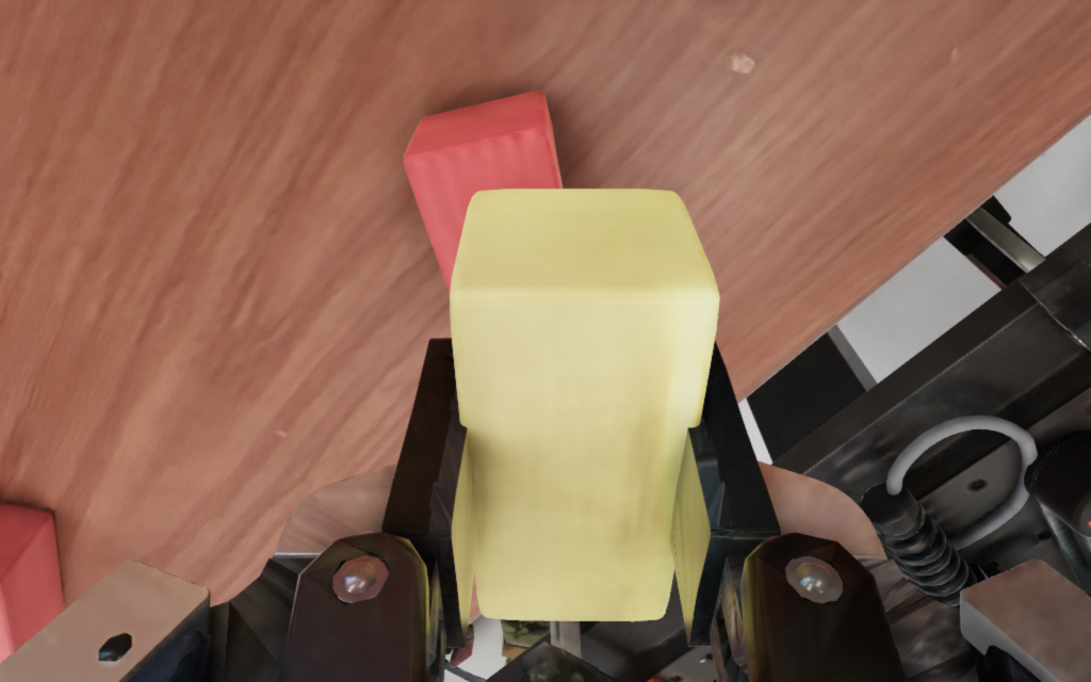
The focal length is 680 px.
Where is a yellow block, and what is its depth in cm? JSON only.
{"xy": [601, 438], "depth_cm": 8.3}
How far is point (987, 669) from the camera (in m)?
0.056
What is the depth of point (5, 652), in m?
0.227
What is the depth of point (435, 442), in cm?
7.9
